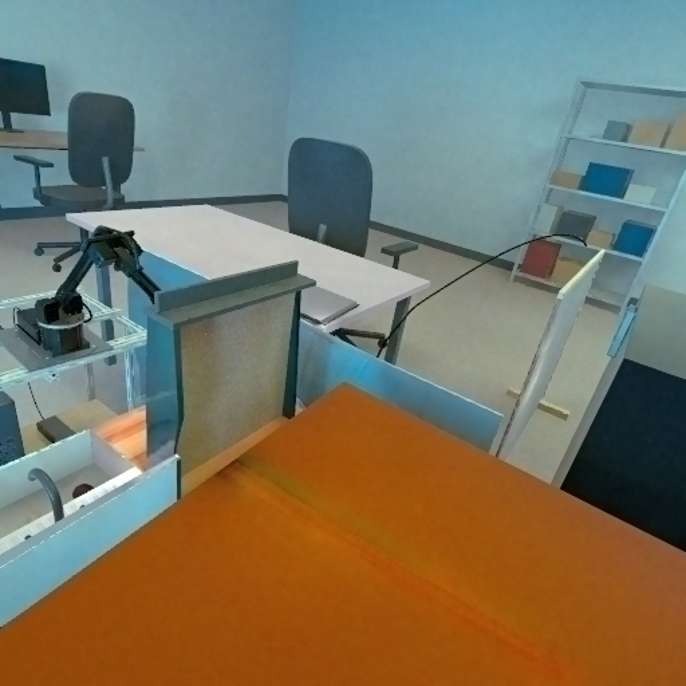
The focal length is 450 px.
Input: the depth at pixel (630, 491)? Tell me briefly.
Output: 0.848 m or so.
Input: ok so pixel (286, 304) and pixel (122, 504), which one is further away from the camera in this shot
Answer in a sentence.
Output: Pixel (286, 304) sits farther back.
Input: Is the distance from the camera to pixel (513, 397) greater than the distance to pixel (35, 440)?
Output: yes
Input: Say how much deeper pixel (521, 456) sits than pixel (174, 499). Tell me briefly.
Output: 1.183 m more distance.
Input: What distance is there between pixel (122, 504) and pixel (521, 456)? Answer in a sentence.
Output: The distance is about 1.743 m.
